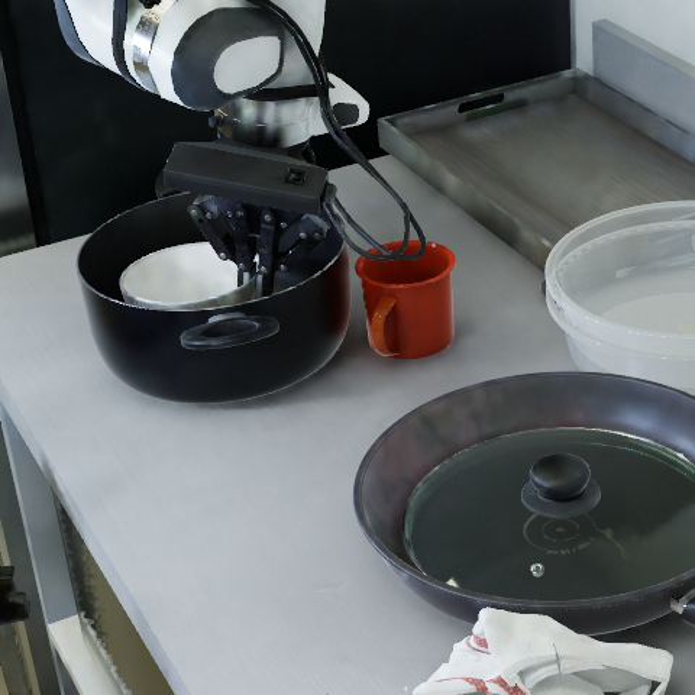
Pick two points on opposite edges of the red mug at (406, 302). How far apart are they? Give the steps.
True size: about 8.0 cm
Edge pixels: (364, 311), (451, 294)
Size in the image = sqrt((451 - 364)^2 + (311 - 294)^2) = 89 px
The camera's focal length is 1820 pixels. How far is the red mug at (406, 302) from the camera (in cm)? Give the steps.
Depth = focal length * true size / size in the image = 1820 * 8.0 / 89 = 163.6 cm
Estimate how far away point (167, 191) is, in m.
1.761
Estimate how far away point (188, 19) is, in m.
1.397
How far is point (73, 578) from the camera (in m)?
1.888
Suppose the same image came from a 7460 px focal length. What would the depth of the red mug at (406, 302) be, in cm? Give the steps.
Depth = focal length * true size / size in the image = 7460 * 8.0 / 89 = 670.6 cm
